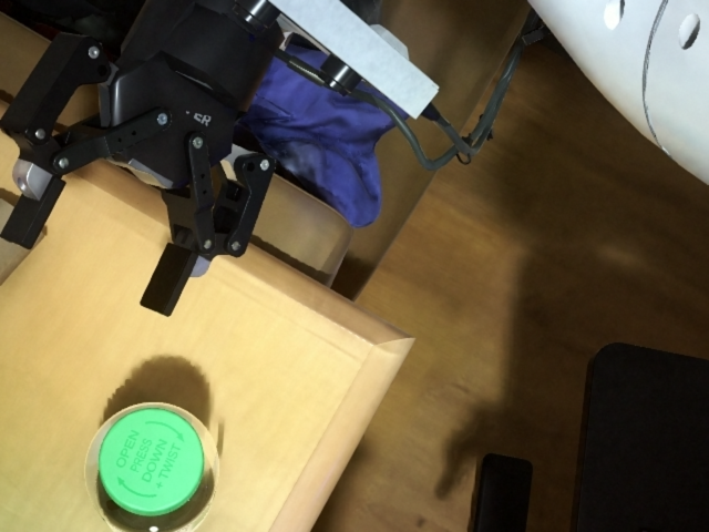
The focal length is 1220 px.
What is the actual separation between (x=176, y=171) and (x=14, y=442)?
0.298 m

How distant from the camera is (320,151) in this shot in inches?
44.40

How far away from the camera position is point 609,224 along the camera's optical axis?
1.795 meters

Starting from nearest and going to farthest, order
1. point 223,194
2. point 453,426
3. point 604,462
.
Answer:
point 223,194, point 604,462, point 453,426

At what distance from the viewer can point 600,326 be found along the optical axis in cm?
174.9

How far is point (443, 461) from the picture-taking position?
166.4 cm

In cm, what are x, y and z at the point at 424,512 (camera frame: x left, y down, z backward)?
(-9.5, 33.2, -164.1)

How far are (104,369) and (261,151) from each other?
1.366ft

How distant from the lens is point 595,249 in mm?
1781

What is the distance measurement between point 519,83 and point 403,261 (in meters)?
0.338

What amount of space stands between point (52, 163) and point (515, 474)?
3.658 ft

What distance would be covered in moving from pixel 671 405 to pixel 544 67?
988mm

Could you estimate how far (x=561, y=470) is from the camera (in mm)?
1683

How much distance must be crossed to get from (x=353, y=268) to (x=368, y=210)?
106 mm

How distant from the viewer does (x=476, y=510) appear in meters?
1.574

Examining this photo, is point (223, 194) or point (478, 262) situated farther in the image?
point (478, 262)

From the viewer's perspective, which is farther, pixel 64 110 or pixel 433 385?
pixel 433 385

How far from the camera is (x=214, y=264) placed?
891 mm

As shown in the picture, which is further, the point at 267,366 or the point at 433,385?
the point at 433,385

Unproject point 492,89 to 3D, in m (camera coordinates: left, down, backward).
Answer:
(-0.207, -0.265, -1.830)

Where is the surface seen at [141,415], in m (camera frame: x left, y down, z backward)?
(0.122, 0.085, -0.697)

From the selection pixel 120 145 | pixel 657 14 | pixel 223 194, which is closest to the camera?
pixel 657 14

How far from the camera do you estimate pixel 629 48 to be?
0.393 metres
